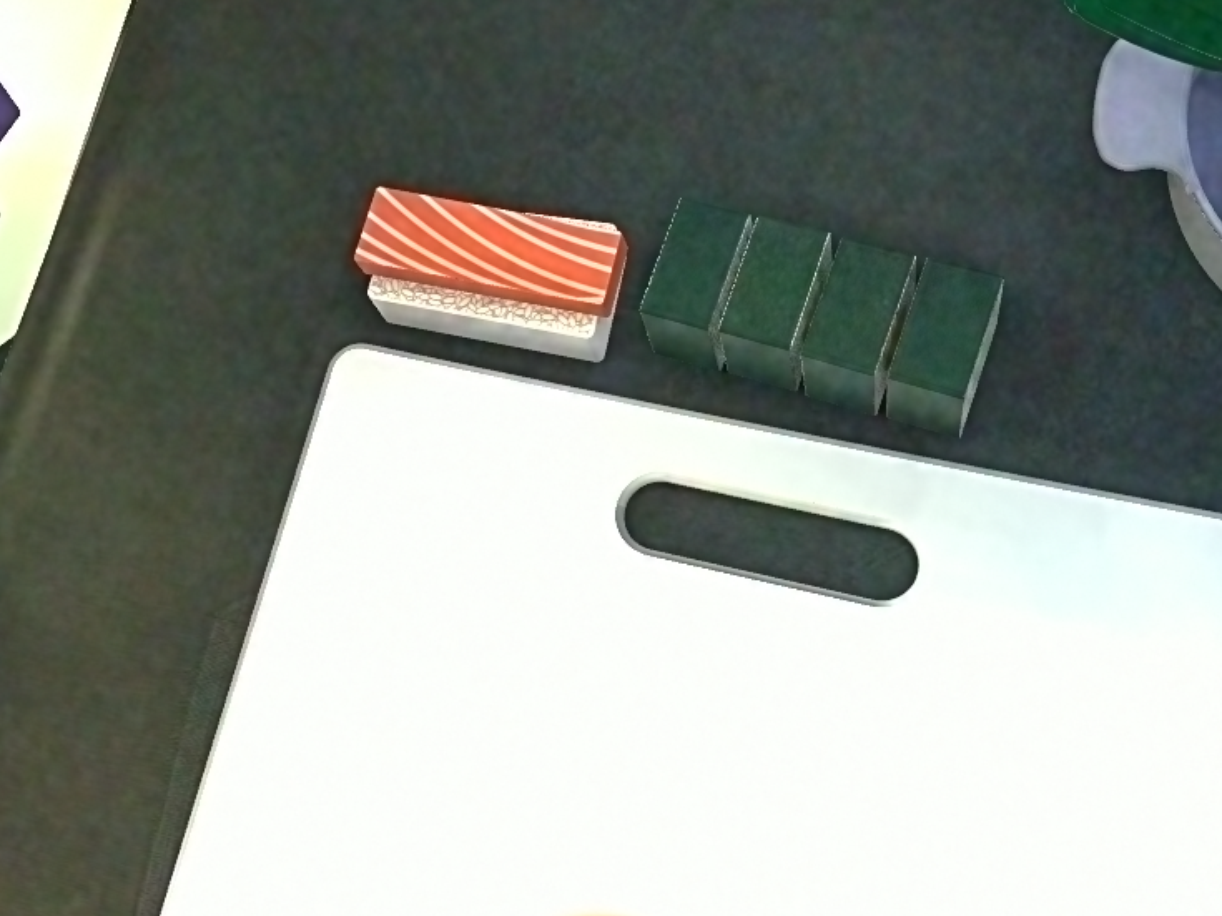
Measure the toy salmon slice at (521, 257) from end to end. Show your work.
Actual size: about 7.9 cm
Edges: (362, 228), (619, 275)
Size in the image = sqrt((619 - 362)^2 + (275 - 228)^2) = 261 px
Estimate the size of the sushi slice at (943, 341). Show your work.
Actual size: about 4.7 cm
Edges: (917, 425), (968, 267)
Size in the image = sqrt((968 - 917)^2 + (425 - 267)^2) = 166 px
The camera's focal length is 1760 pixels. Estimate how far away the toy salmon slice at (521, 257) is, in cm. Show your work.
Depth = focal length * actual size / size in the image = 1760 * 7.9 / 261 = 53.3 cm
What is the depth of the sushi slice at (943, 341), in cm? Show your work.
Depth = focal length * actual size / size in the image = 1760 * 4.7 / 166 = 49.8 cm
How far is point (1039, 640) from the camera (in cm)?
46.1
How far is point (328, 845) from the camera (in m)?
0.49
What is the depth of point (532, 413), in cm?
51.8
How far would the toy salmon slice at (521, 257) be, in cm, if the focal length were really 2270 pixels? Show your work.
Depth = focal length * actual size / size in the image = 2270 * 7.9 / 261 = 68.7 cm
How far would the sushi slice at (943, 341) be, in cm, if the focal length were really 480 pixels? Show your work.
Depth = focal length * actual size / size in the image = 480 * 4.7 / 166 = 13.6 cm
